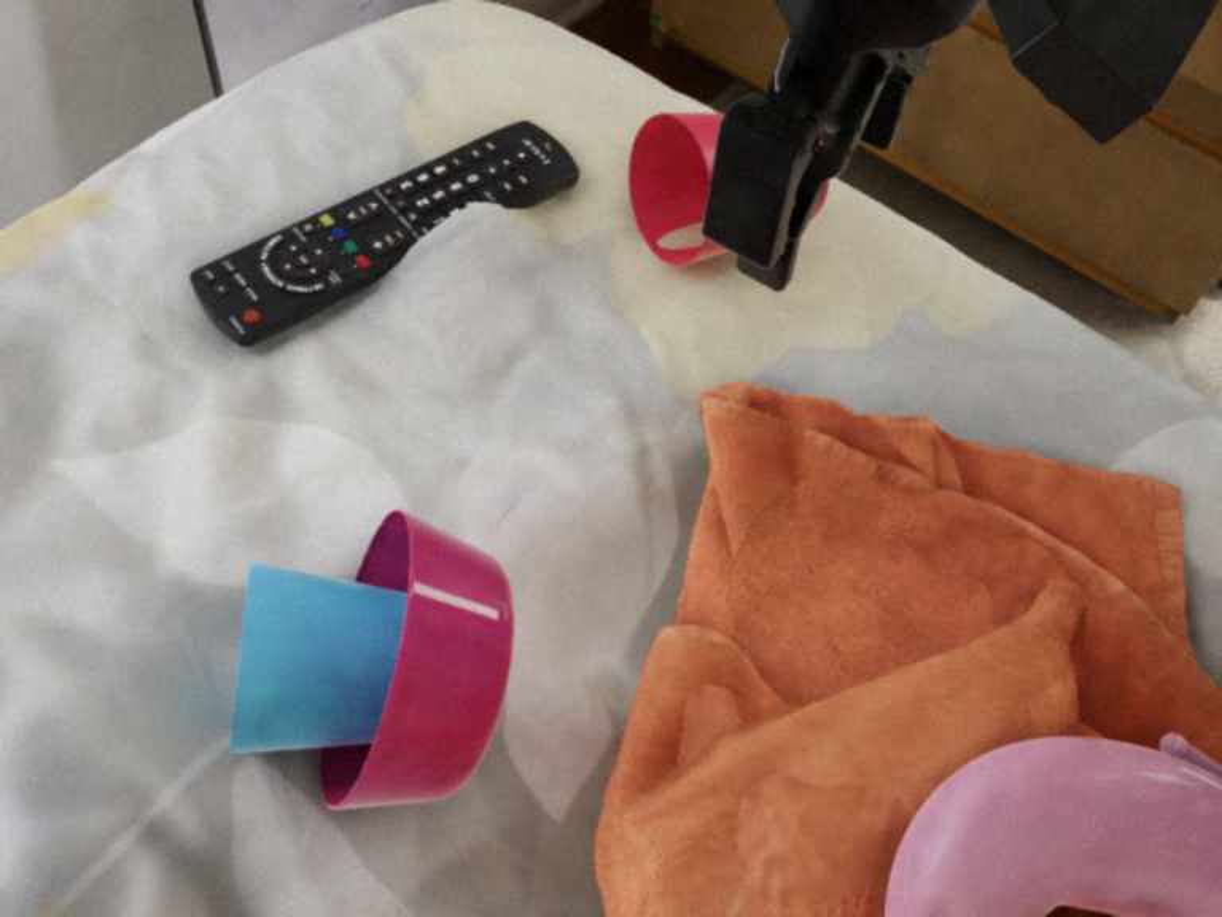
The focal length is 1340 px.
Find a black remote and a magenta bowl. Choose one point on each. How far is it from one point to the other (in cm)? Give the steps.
Black remote: at (530, 166), depth: about 71.1 cm
Magenta bowl: at (467, 661), depth: about 48.6 cm
Offset across the image: about 22.9 cm
Depth offset = 71.1 - 48.6 = 22.5 cm
Total distance = sqrt(offset across the image^2 + depth offset^2) = sqrt(22.9^2 + 22.5^2) = 32.1 cm
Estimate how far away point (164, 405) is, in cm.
62.2
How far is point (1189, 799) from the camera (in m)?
0.423
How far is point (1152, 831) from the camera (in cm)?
41.6
